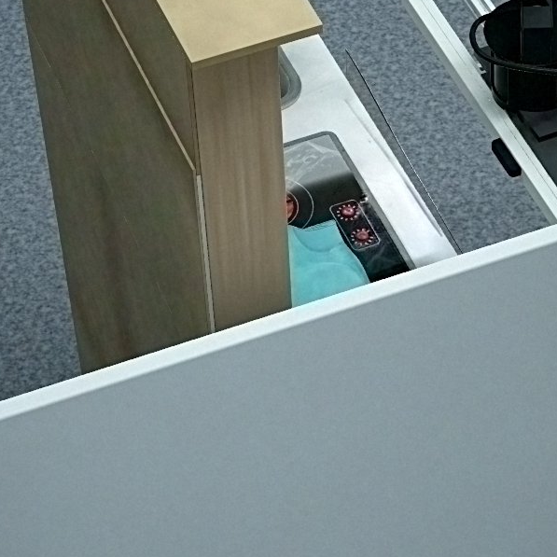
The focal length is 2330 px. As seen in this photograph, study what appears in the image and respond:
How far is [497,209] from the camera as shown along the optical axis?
322.7 centimetres

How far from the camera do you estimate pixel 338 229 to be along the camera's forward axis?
7.594 feet

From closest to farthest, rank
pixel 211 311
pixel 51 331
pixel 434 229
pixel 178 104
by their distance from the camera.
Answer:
1. pixel 178 104
2. pixel 211 311
3. pixel 434 229
4. pixel 51 331

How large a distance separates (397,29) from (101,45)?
136.4cm

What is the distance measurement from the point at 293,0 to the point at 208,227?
226 millimetres

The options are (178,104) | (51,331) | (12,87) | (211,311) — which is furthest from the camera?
(12,87)

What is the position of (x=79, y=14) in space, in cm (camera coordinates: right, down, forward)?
(-19.1, -25.4, 224.1)

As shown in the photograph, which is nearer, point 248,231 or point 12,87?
point 248,231

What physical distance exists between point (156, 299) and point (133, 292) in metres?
0.119

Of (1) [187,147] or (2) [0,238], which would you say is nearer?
(1) [187,147]

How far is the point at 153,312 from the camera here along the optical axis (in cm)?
234.9

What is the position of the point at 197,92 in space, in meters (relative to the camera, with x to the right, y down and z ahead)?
(-0.066, -0.151, 1.895)

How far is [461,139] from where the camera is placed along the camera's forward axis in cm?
332.5

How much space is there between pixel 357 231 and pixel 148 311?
0.234 m

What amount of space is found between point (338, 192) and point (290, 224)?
0.211ft

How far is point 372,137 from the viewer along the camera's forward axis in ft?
7.901

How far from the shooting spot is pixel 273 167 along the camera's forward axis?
1986mm

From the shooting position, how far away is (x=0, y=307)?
123.63 inches

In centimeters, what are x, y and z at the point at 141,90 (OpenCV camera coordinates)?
(-12.1, -16.7, 206.2)

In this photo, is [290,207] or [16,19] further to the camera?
[16,19]

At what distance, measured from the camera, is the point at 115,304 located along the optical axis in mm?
2571

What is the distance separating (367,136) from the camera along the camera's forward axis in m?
2.410

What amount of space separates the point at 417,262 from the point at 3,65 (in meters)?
1.344
